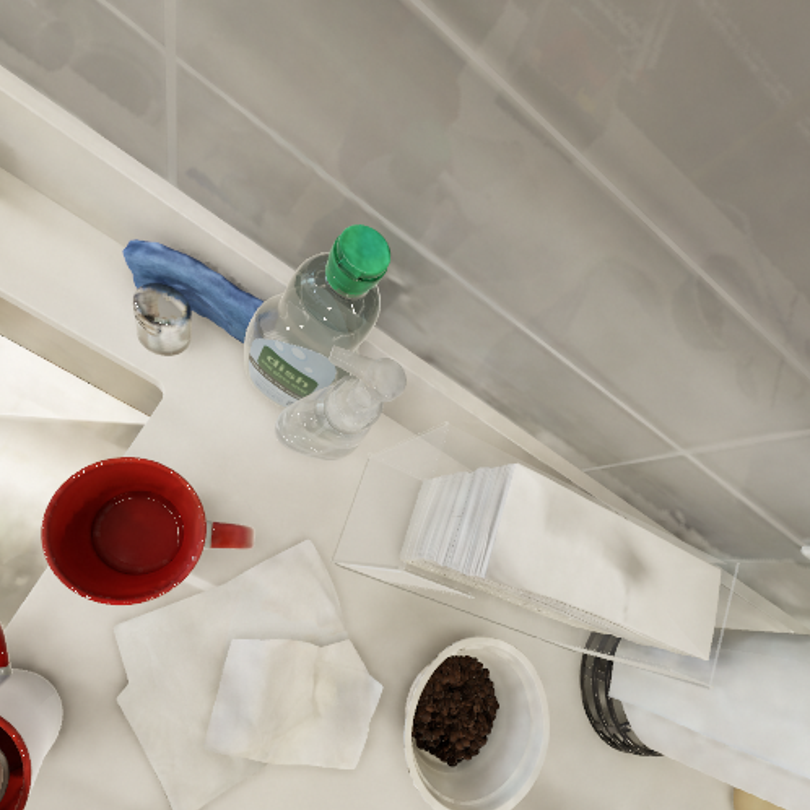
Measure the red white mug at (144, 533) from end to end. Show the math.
Actual span ≈ 8.8 cm
Edges: (105, 460), (173, 588)
Span in the image = √((173 - 105)² + (588 - 460)²) = 145 px
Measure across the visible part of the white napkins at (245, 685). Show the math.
Actual span ≈ 15.1 cm
Edges: (204, 592), (281, 764)
Span in the image = √((281 - 204)² + (764 - 592)²) = 188 px
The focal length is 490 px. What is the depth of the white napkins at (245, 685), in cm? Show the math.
Distance = focal length × actual span / span in the image = 490 × 15.1 / 188 = 39.4 cm
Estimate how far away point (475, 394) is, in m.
0.41
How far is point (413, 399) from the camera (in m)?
0.44
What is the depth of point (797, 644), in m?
0.41
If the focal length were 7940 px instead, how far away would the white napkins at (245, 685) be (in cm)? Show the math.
Distance = focal length × actual span / span in the image = 7940 × 15.1 / 188 = 637.7 cm
